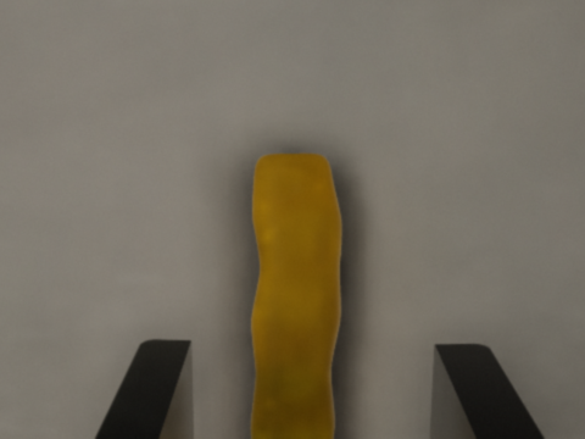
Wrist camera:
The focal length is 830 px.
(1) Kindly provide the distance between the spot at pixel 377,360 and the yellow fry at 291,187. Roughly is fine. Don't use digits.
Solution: three centimetres
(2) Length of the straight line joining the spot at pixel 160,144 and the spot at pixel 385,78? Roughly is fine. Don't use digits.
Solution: four centimetres
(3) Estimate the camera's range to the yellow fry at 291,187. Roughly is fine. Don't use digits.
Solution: thirteen centimetres
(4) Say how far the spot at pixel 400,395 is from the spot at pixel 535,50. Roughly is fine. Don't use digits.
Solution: six centimetres
